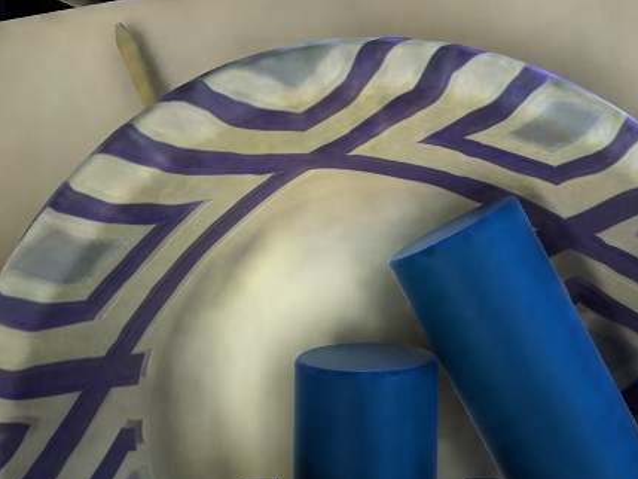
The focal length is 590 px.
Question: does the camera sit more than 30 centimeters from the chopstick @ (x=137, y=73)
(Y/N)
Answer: N

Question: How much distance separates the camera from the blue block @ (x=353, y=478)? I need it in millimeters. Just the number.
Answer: 107

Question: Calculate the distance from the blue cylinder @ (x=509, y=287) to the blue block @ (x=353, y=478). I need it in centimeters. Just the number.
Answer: 4.4

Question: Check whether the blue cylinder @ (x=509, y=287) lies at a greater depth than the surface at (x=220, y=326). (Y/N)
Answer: N

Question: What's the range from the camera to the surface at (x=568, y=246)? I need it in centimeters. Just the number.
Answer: 12.3

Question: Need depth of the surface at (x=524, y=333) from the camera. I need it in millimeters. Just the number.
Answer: 104

